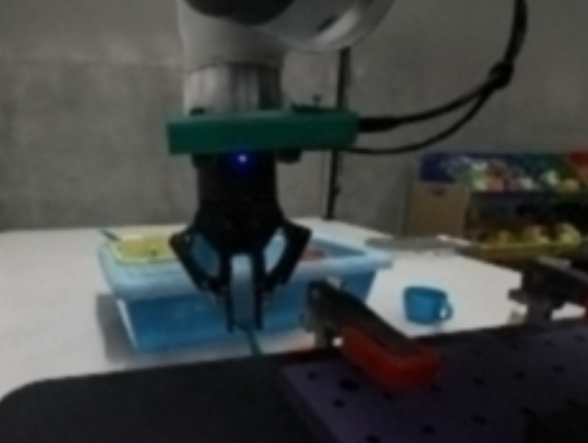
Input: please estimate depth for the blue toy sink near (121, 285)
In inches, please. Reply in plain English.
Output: From where the picture was taken, the blue toy sink near (121, 285) is about 16.6 inches away.
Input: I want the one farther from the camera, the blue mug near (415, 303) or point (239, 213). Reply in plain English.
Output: As for the blue mug near (415, 303) and point (239, 213), the farther away is the blue mug near (415, 303).
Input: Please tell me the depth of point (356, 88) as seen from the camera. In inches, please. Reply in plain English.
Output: The camera is separated from point (356, 88) by 66.9 inches.
